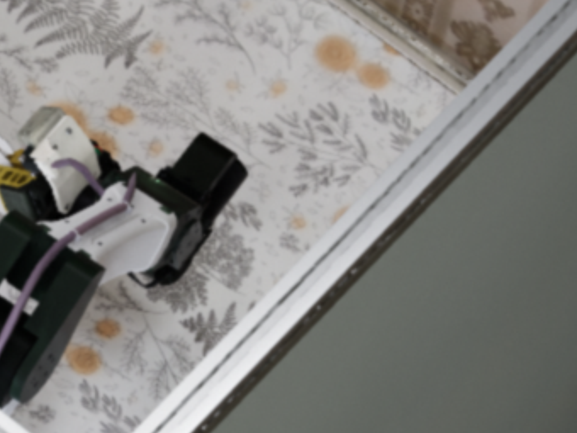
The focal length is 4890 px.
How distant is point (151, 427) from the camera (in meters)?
3.219

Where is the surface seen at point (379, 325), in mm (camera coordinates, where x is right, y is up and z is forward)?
(64, -76, 3423)

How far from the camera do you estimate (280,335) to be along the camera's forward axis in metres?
3.265

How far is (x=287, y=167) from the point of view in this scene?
442.3 cm

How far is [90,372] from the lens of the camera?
429.4 centimetres

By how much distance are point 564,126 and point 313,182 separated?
923 mm

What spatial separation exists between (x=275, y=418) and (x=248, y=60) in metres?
1.167

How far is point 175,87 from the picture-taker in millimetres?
4453

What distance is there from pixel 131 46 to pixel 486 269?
0.946 metres

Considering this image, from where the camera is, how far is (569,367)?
407.7 centimetres

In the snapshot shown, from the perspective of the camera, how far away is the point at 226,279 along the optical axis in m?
4.357

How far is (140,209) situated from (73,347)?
0.327 m

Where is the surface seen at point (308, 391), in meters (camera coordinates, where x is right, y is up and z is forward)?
(0.013, -0.121, 3.372)

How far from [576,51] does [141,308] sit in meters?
0.992

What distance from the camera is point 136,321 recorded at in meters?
4.325

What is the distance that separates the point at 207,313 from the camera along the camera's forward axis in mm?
4337

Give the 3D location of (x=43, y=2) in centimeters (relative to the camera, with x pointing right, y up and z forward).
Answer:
(-22.5, 19.6, 448.4)
